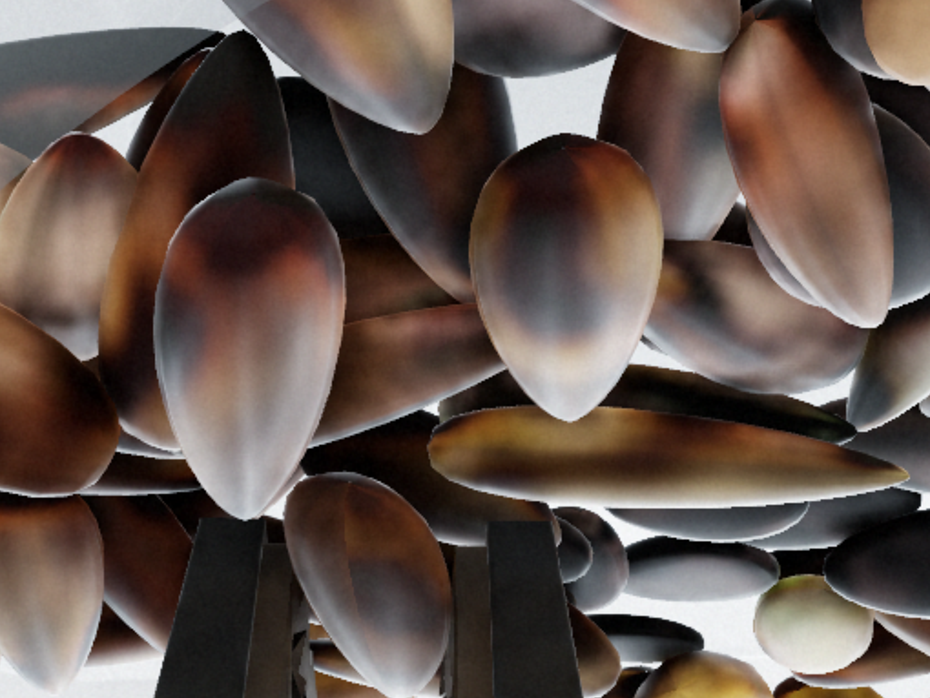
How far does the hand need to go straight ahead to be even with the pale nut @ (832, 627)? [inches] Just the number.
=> 0.3
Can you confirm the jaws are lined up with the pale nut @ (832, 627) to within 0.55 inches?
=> No.
